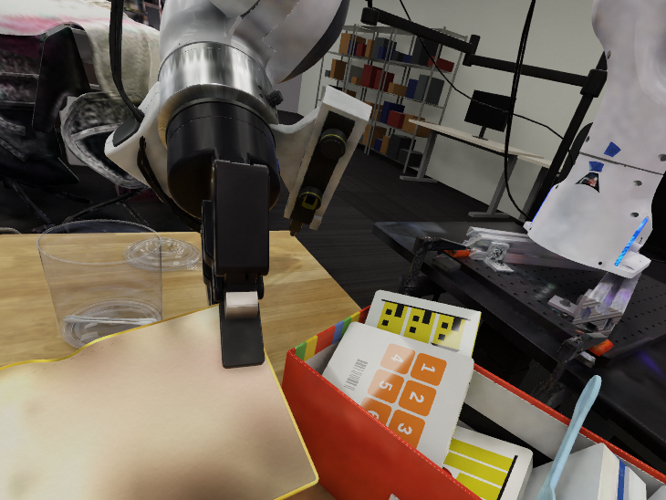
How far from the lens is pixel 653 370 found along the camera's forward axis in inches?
16.44

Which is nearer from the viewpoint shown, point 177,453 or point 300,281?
point 177,453

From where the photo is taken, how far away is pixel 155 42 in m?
1.397

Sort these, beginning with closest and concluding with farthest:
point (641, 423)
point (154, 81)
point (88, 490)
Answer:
1. point (88, 490)
2. point (641, 423)
3. point (154, 81)

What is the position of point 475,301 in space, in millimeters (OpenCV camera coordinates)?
(210, 77, 505)

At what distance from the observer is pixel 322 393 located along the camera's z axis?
229mm

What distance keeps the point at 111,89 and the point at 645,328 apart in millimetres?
1736

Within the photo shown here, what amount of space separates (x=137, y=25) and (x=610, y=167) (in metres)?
1.574

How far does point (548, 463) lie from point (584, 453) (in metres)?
0.029

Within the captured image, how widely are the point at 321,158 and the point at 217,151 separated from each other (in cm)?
9.2

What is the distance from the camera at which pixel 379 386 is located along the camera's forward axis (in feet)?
0.829

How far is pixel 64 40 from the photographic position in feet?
5.049

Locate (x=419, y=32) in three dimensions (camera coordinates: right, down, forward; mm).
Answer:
(202, -488, 860)

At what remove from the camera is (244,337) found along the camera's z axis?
19.7 cm

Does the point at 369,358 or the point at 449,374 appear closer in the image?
the point at 449,374

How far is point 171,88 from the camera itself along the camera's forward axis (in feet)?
0.865

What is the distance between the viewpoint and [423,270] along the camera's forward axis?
59.8 centimetres

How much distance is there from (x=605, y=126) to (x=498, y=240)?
8.27 inches

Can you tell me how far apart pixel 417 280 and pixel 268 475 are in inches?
18.31

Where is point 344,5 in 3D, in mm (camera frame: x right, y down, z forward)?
(11, -182, 292)

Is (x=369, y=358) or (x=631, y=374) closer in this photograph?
(x=369, y=358)

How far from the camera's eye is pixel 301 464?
0.173 m

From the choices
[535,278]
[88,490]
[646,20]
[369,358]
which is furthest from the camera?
[535,278]
